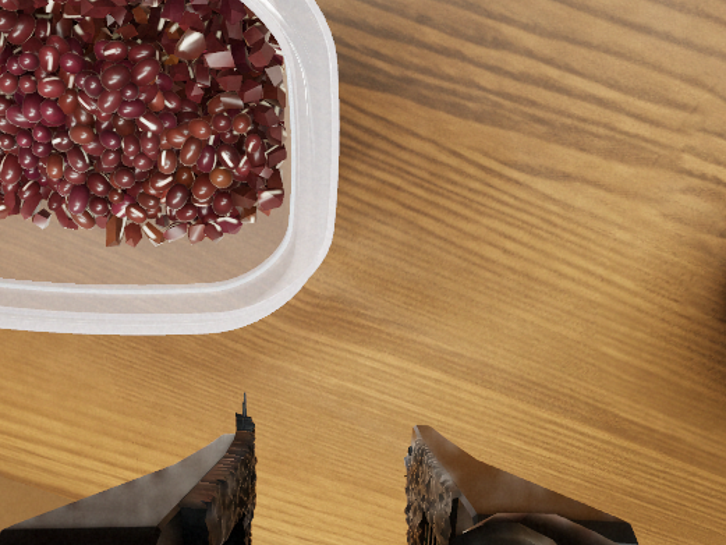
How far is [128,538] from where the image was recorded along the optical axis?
103 mm

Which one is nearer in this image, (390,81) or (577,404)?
(390,81)

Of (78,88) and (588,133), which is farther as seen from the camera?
(588,133)

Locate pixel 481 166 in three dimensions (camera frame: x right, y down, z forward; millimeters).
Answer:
(41, -37, 292)

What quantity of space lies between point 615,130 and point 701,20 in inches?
1.66

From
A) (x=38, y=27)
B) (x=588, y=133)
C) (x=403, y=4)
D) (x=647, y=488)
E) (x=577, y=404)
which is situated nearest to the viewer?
(x=38, y=27)

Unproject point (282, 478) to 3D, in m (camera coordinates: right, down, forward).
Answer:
(-0.038, 0.098, 0.395)

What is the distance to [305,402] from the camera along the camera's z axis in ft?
1.194

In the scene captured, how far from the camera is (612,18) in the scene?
0.852 feet

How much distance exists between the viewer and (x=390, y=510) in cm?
40.5

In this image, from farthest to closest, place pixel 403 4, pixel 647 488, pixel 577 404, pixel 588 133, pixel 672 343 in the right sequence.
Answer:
pixel 647 488
pixel 577 404
pixel 672 343
pixel 588 133
pixel 403 4

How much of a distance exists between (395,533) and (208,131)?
253 mm

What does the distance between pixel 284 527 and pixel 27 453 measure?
0.427 ft

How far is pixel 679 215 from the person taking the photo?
0.986 feet

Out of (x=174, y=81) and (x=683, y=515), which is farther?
(x=683, y=515)

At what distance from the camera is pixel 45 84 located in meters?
0.229

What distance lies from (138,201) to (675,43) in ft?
0.568

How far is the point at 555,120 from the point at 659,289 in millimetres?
84

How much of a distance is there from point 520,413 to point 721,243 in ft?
0.358

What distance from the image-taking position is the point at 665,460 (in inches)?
14.79

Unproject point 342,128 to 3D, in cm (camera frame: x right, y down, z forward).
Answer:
(-0.7, -4.9, 28.5)

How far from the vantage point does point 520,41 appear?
26.5 centimetres

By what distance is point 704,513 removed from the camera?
1.299 ft
